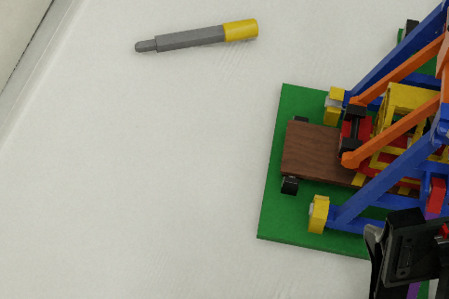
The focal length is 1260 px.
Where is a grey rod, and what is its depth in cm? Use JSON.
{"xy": [227, 32], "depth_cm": 118.4}
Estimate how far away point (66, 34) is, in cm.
119.5
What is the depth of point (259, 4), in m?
1.226
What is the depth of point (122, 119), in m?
1.145
